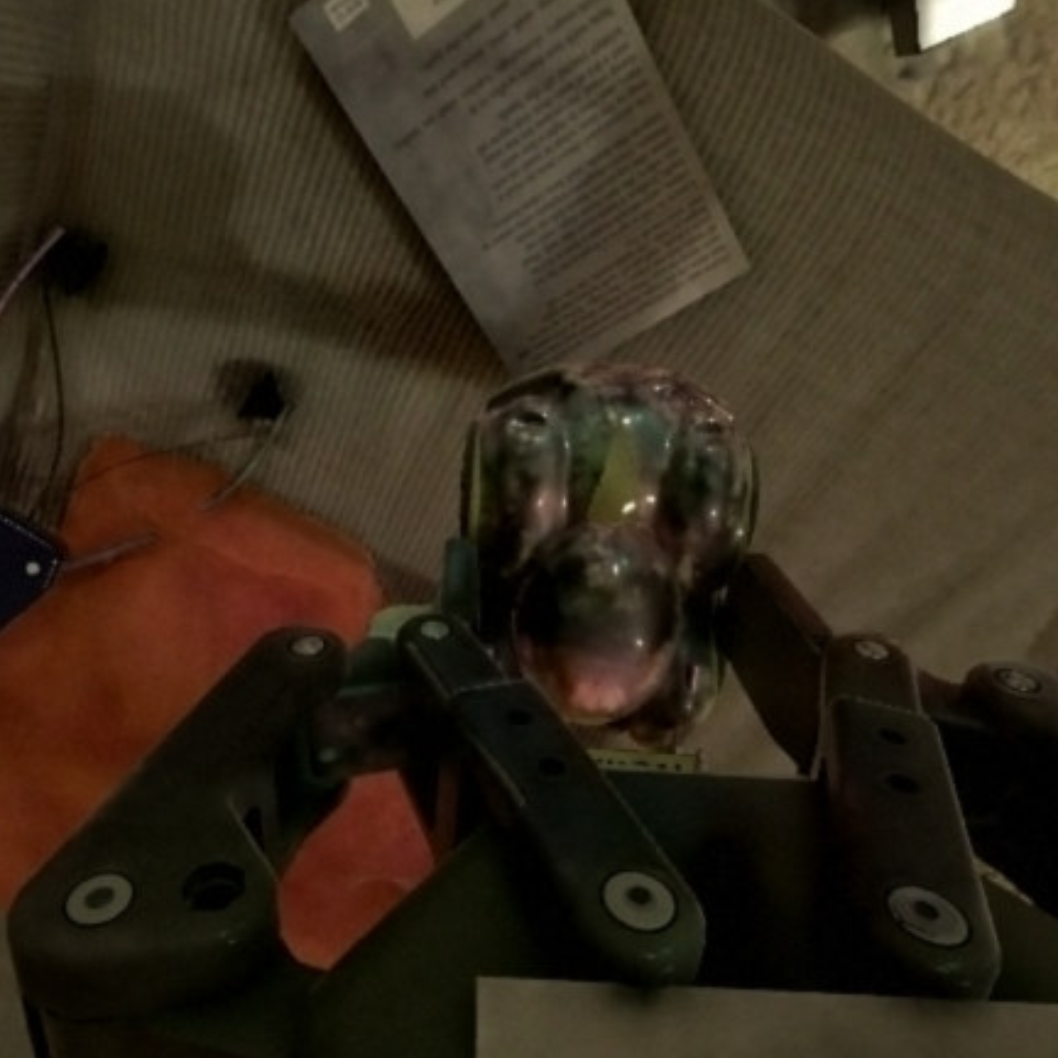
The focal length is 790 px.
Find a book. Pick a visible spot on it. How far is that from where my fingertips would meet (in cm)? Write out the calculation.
Where the fingertips would meet: pixel (599, 581), depth ~ 17.0 cm
Book: pixel (603, 224), depth ~ 32.0 cm
Forward = object depth - fingertip depth = 32.0 - 17.0 = 15.0 cm
Right of the fingertips ~ 2.8 cm
Down from the fingertips ~ -13.8 cm
Distance = sqrt(forward**2 + right**2 + down**2) = sqrt(15.0**2 + 2.8**2 + (-13.8)**2) = 20.6 cm
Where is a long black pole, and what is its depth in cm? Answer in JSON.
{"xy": [18, 566], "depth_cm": 35.7}
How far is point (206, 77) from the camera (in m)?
0.327
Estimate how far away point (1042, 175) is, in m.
0.688
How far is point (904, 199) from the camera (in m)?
0.332
